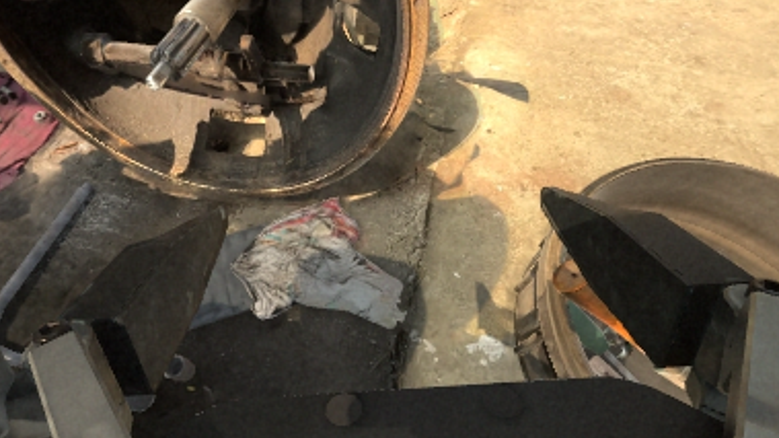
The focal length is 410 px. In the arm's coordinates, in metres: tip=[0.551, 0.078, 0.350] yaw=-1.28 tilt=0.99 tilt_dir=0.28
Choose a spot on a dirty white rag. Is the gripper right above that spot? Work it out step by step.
Dirty white rag: pixel (321, 243)
Going straight down, the gripper lands at: (378, 375)
Offset right in the picture ~ -0.068 m
Offset up in the picture ~ 0.171 m
Picture right, in the arm's axes = (cos(yaw), sin(yaw)) = (cos(-1.28), sin(-1.28)) = (0.287, -0.958)
Picture up, in the arm's axes = (-sin(yaw), cos(yaw)) = (0.958, 0.287)
Move = offset right * picture right + offset up * picture up = -0.068 * (0.287, -0.958) + 0.171 * (0.958, 0.287) = (0.144, 0.114) m
Target = tip + move = (0.551, 0.078) + (0.144, 0.114) = (0.695, 0.192) m
Distance to move = sqrt(0.144**2 + 0.114**2) = 0.184 m
Lined up (within 0.02 m)? 0.184 >= 0.02, so no
